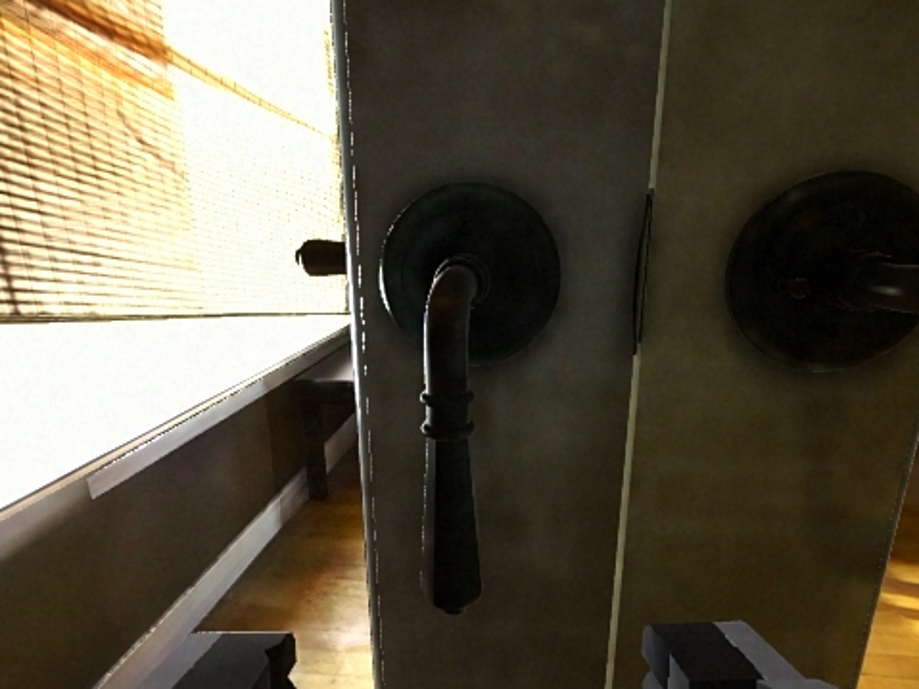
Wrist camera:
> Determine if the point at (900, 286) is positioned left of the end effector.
No.
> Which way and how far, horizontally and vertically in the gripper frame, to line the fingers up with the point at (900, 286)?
11.7cm right, 6.7cm up.
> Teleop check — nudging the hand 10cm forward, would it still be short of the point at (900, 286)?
No.
